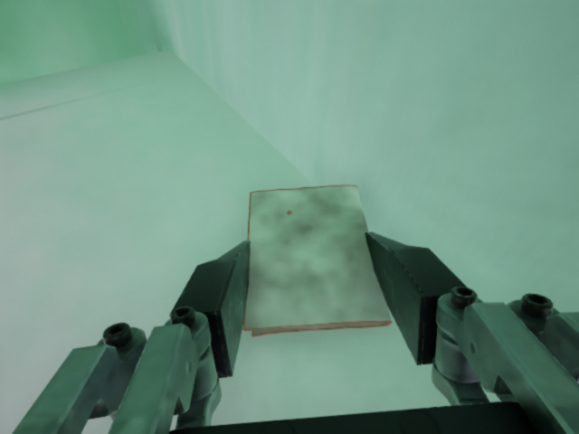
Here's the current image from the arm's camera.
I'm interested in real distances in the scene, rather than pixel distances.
- the spot at pixel (x=210, y=366) to the spot at pixel (x=437, y=381) dist: 5.3cm
- d(the spot at pixel (x=277, y=328), the spot at pixel (x=263, y=206)): 5.8cm
- the spot at pixel (x=263, y=206) distance from viewpoint: 14.9cm
- depth reading for the spot at pixel (x=210, y=366): 7.3cm
